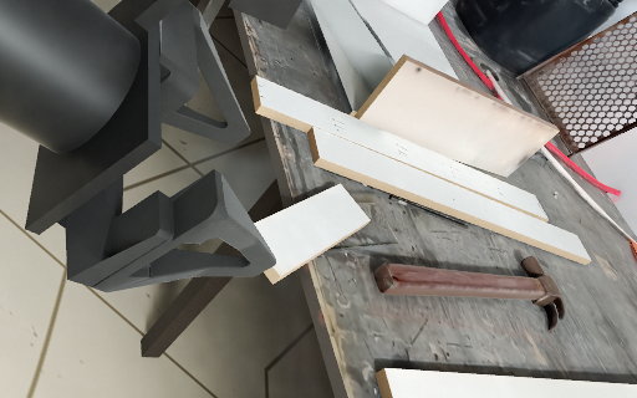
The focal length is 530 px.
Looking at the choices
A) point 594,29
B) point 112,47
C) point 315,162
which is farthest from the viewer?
point 594,29

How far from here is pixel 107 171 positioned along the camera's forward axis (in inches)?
7.19

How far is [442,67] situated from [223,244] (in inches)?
24.51

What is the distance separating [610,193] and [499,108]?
728 millimetres

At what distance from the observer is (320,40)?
942 millimetres

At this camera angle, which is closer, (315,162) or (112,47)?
(112,47)

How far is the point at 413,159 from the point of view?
0.847 metres

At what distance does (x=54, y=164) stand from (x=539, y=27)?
4.916 feet

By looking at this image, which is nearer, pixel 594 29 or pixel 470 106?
pixel 470 106

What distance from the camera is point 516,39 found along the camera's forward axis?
1474 mm

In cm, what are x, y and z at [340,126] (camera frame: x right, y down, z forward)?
(3.2, -10.5, 77.5)

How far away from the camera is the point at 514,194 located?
100.7 cm

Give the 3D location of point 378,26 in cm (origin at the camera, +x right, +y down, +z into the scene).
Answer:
(12.6, -36.1, 112.0)

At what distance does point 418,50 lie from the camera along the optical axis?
117.4cm

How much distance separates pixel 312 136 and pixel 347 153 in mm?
56

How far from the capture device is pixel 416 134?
2.915 ft

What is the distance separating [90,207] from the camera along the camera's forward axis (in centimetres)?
21.1

